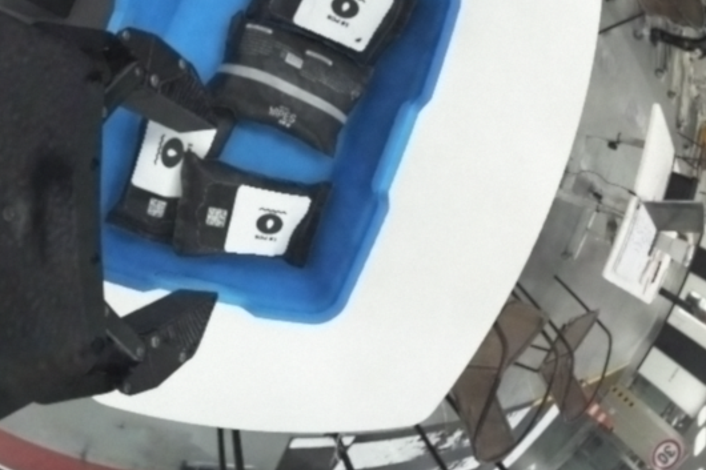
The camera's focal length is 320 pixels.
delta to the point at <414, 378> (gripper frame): 18.7 cm to the right, 26.4 cm down, 26.8 cm forward
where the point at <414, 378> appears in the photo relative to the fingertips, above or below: below
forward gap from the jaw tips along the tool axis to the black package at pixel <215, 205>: 3.7 cm
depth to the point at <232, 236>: 24.2 cm
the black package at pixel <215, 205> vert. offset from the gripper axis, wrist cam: 0.4 cm up
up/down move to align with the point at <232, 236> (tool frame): 2.0 cm down
